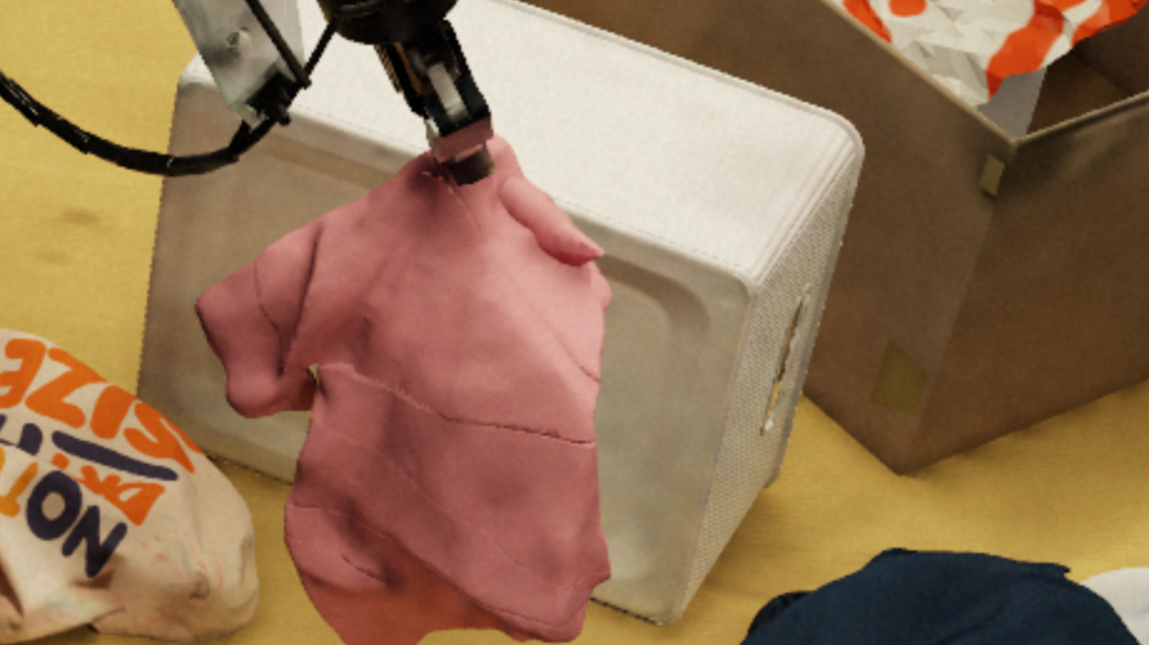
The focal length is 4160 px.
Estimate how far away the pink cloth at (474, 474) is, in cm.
212.8
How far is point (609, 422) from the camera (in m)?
2.41
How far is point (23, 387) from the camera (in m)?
2.45
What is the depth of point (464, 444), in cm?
211.0
